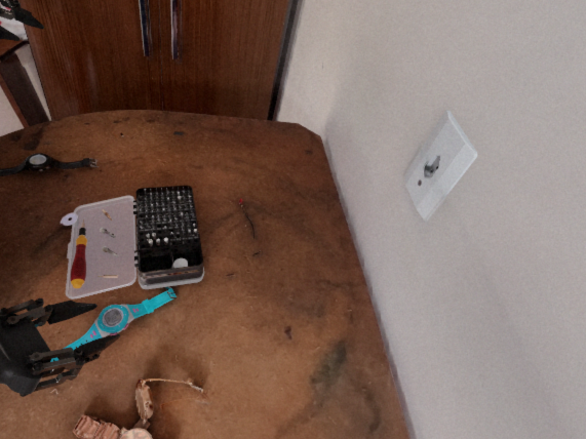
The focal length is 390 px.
Prompt: Which one's nearer, the spot at [134, 32] or the black watch at [39, 163]?
Response: black watch at [39, 163]

Prompt: In this picture, how far from the camera is the black bit case at [164, 216]? [cm]
Response: 61.6

Prompt: distance from camera to the turquoise digital watch at [111, 315]? [cm]
Response: 53.1

